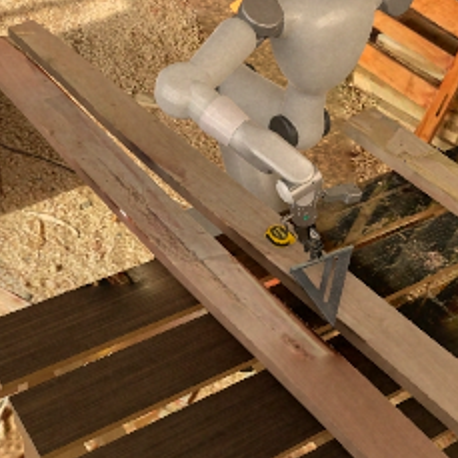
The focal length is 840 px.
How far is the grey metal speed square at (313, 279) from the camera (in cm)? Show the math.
Actual span ≈ 12.2 cm
Edge pixels: (292, 274), (343, 287)
Span in the image = √((343 - 292)² + (287 - 274)²) = 53 px
Distance from the camera = focal length · actual span / span in the image = 840 · 12.2 / 53 = 193.4 cm
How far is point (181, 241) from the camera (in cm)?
201.6
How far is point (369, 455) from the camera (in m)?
1.620
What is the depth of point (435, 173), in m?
2.311
